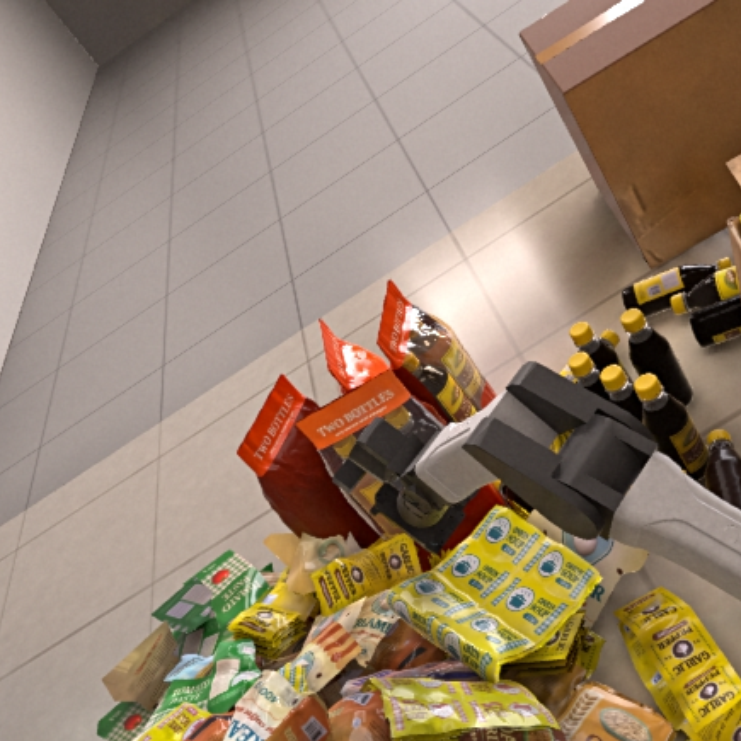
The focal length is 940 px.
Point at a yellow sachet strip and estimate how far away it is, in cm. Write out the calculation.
Position in the image: (668, 660)
Opposite edges: (654, 698), (722, 651)
Size in the image = sqrt((722 - 654)^2 + (698 - 651)^2) = 83 px
Real size ≈ 9.2 cm
Depth = focal length * real size / size in the image = 940 * 9.2 / 83 = 104.2 cm
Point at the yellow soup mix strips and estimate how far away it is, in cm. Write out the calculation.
Position in the image: (423, 721)
Opposite edges: (385, 713), (549, 713)
Size in the image = 549 - 385 = 164 px
Real size ≈ 17.6 cm
Depth = focal length * real size / size in the image = 940 * 17.6 / 164 = 100.9 cm
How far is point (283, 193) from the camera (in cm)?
282.3
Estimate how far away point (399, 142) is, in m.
2.624
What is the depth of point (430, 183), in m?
2.337
